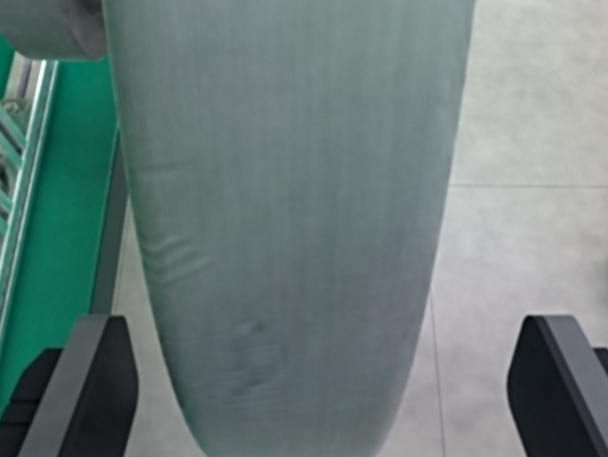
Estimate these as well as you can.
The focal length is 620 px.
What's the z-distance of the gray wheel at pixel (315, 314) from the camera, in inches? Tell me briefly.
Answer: The gray wheel at pixel (315, 314) is at a depth of 2.9 inches.
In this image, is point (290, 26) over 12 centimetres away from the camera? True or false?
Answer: False
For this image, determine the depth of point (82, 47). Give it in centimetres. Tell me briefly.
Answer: The z-distance from the camera to point (82, 47) is 18.1 centimetres.
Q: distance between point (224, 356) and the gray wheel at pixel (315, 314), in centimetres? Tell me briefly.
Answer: The distance from point (224, 356) to the gray wheel at pixel (315, 314) is 1.4 centimetres.
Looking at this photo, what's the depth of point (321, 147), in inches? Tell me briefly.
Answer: The camera sees point (321, 147) at a depth of 2.4 inches.
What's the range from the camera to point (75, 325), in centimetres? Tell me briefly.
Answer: The camera is separated from point (75, 325) by 9.9 centimetres.
